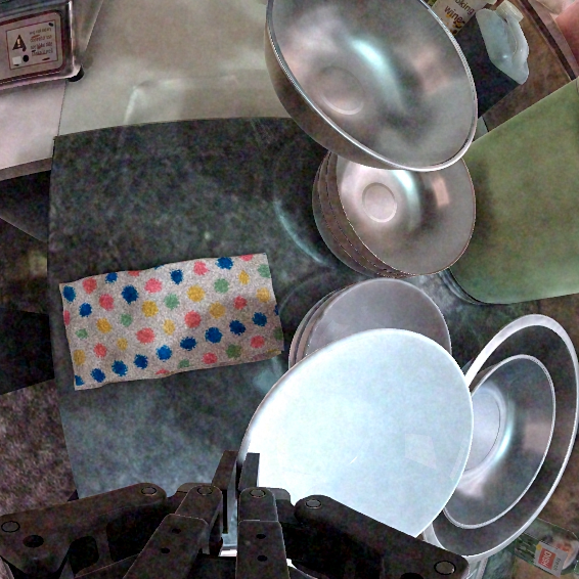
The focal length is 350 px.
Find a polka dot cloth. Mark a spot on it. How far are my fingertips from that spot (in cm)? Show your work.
Where the fingertips would meet: at (242, 470), depth ~ 14.7 cm
Polka dot cloth: at (228, 304), depth ~ 31.2 cm
Forward = object depth - fingertip depth = 31.2 - 14.7 = 16.5 cm
Right of the fingertips ~ -1.8 cm
Down from the fingertips ~ -7.3 cm
Total distance = sqrt(forward**2 + right**2 + down**2) = sqrt(16.5**2 + (-1.8)**2 + (-7.3)**2) = 18.1 cm
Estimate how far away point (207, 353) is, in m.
0.308
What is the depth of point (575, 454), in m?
0.294
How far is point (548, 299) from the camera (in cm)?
36.0
